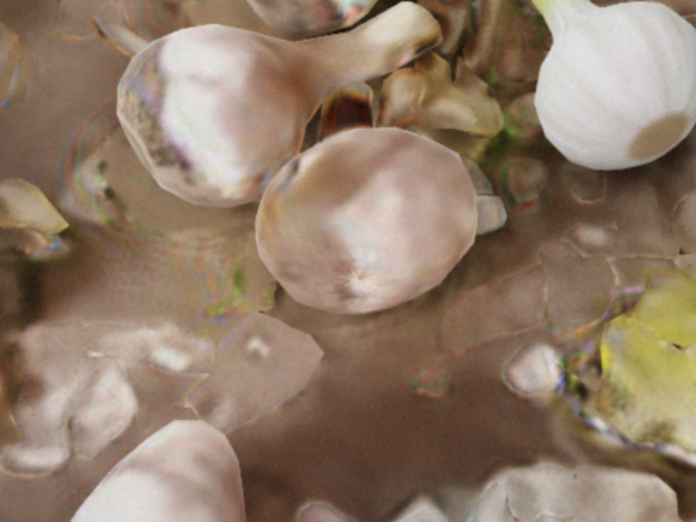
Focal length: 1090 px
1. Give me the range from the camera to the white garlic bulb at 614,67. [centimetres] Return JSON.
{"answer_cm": 27.2}
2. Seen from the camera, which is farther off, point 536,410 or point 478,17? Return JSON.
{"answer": "point 478,17"}
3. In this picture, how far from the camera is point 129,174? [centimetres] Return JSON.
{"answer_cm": 33.5}
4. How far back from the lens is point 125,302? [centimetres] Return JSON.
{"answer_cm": 31.3}
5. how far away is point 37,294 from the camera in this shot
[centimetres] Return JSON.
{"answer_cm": 31.9}
